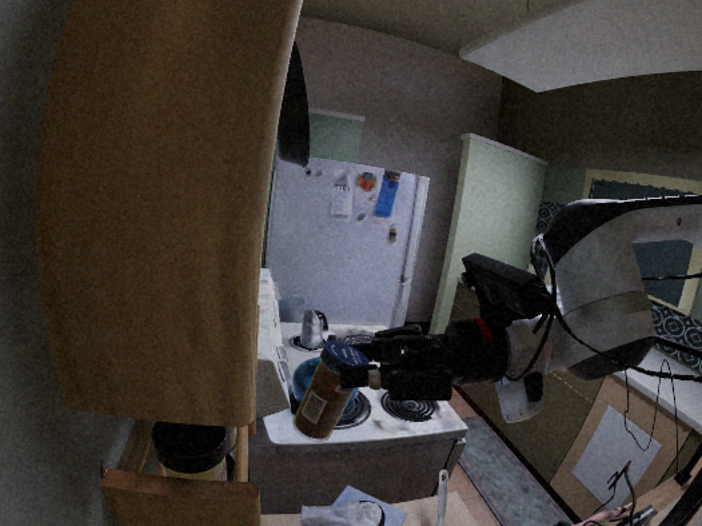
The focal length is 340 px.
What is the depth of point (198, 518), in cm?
15.8
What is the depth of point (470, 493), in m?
1.683
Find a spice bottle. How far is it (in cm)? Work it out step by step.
Location: (315, 422)
Edge pixels: (304, 394), (342, 412)
Size in pixels = sqrt((342 - 304)^2 + (412 - 394)^2) = 42 px
Physical size: about 4.5 cm
Depth = focal length * physical size / size in pixels = 340 * 4.5 / 42 = 36.4 cm
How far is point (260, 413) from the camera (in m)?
0.708
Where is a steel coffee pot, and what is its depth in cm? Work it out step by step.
Location: (310, 330)
Edge pixels: (312, 348), (317, 309)
Size in pixels = sqrt((317 - 312)^2 + (348 - 309)^2) = 39 px
Physical size: about 14.8 cm
Depth = focal length * physical size / size in pixels = 340 * 14.8 / 39 = 129.0 cm
